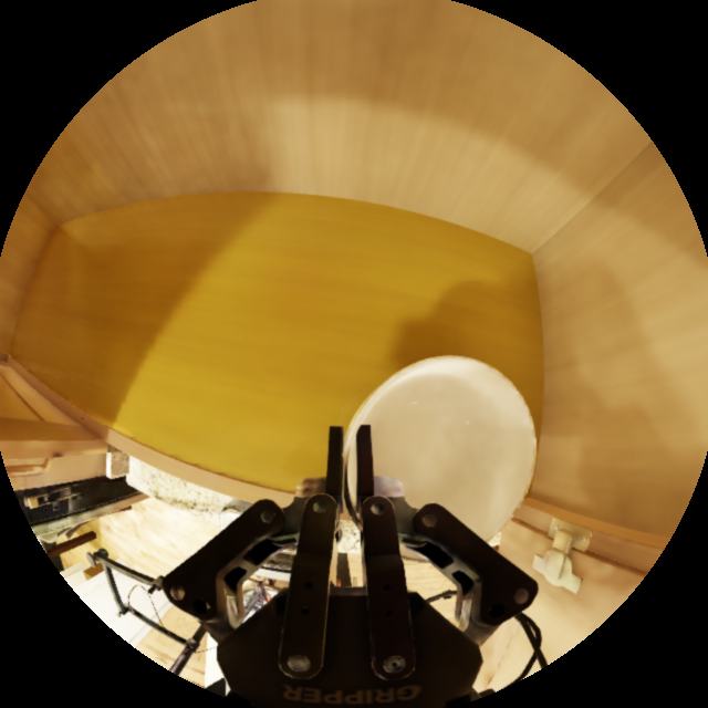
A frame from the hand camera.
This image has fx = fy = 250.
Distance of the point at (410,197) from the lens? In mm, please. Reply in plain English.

It's roughly 218 millimeters from the lens.

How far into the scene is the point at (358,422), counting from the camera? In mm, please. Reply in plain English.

Somewhere near 105 millimeters.

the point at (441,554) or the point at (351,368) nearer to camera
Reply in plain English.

The nearer one is the point at (441,554).

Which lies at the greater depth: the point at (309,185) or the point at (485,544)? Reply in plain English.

It's the point at (309,185).

